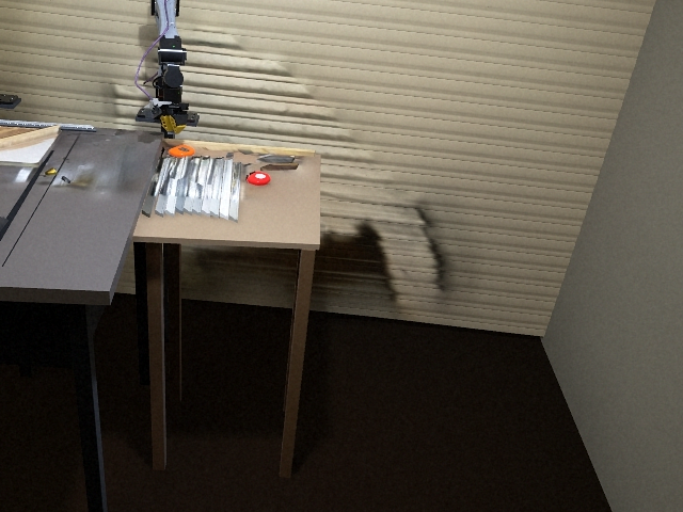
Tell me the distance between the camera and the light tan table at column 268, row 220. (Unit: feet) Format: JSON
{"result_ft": 6.9}
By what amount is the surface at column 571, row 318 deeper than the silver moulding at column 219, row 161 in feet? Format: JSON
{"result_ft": 2.2}
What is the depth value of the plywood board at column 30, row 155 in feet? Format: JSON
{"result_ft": 7.1}
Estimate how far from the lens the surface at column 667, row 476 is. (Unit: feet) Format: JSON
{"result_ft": 7.2}
